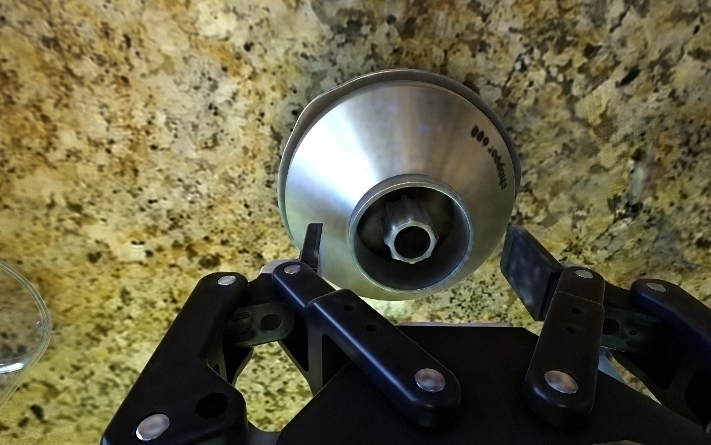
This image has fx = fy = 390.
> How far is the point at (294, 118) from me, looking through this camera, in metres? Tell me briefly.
The distance between the lens and the point at (294, 118) is 0.234 m.
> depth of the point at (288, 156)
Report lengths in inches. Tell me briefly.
The distance between the lens and the point at (288, 156) is 8.4 in.
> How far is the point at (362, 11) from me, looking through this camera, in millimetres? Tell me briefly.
From the viewpoint of this photo, the point at (362, 11) is 212 mm away.
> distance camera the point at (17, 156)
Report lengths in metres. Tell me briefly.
Seen from the camera, the point at (17, 156) lies at a depth of 0.241 m.
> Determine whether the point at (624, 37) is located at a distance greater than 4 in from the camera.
yep
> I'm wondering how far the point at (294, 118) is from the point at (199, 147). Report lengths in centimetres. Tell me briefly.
The distance of the point at (199, 147) from the point at (294, 118) is about 6.2 cm.
